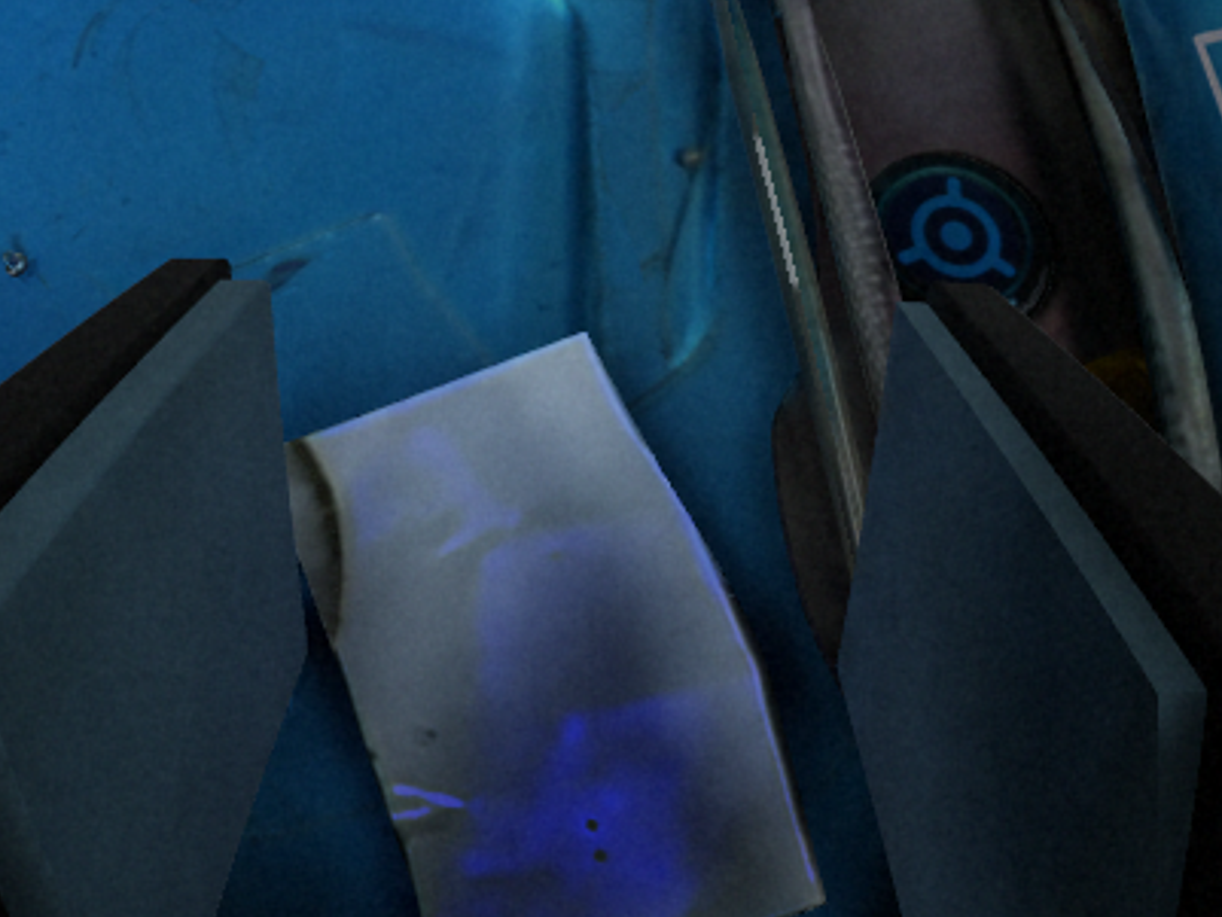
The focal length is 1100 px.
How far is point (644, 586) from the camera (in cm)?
8.2
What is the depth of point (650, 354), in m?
0.095
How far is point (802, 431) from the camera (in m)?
0.090
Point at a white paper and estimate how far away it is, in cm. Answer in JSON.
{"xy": [525, 659], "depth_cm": 8.0}
